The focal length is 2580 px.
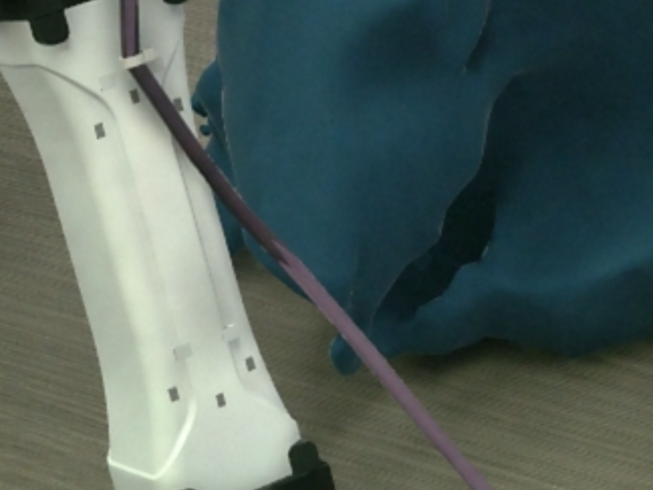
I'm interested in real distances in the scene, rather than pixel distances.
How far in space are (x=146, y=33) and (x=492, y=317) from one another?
0.41 m

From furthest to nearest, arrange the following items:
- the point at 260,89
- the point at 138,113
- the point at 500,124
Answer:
the point at 500,124 > the point at 260,89 > the point at 138,113

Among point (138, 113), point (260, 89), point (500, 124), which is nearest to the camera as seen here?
point (138, 113)

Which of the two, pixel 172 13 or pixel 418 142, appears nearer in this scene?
pixel 172 13

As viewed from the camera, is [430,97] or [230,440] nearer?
[230,440]

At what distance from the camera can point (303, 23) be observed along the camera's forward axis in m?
1.11

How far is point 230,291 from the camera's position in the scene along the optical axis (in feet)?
3.13

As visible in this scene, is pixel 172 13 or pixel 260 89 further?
pixel 260 89

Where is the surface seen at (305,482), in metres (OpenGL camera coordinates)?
(-0.008, -0.089, -0.969)

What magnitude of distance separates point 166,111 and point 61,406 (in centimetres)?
40.1

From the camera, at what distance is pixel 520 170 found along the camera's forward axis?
1290 mm

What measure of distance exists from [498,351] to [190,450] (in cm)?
40.0

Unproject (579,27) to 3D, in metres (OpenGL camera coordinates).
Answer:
(0.117, 0.101, -1.198)

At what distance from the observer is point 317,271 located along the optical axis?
3.763 ft

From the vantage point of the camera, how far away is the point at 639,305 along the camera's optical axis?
128.9 cm

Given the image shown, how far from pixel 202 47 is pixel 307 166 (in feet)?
1.57

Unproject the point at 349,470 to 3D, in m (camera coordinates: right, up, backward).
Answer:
(0.011, -0.109, -1.247)

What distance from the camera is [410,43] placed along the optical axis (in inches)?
44.34

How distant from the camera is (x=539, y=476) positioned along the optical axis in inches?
48.75

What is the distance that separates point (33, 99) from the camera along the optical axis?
93.6 cm

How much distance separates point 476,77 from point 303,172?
0.10m

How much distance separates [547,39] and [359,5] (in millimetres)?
126

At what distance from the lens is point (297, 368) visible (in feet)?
4.32
